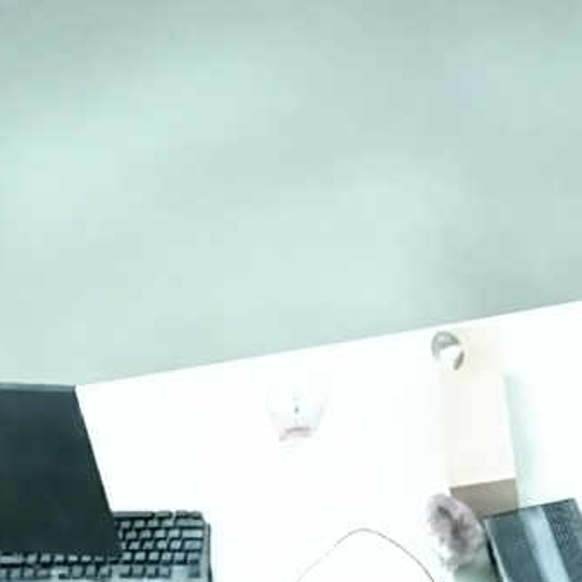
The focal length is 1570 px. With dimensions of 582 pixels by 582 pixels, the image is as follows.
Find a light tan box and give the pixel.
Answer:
(472,391)

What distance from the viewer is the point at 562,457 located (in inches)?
84.37

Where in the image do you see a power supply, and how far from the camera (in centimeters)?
[531, 555], 196.9 centimeters

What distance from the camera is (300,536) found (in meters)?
2.100

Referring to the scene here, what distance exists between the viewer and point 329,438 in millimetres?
2216

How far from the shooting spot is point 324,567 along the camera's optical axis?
206.0 cm

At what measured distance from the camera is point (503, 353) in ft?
7.515

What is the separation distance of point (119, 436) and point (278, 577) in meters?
0.354

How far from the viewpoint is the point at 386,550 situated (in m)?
2.068

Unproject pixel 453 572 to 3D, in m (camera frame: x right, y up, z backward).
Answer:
(0.211, -0.365, -2.030)

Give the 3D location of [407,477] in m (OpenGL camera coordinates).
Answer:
(0.159, -0.256, -2.149)

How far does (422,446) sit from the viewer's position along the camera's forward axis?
218.5 cm

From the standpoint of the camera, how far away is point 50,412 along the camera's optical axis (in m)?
1.740

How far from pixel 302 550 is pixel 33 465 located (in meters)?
0.435
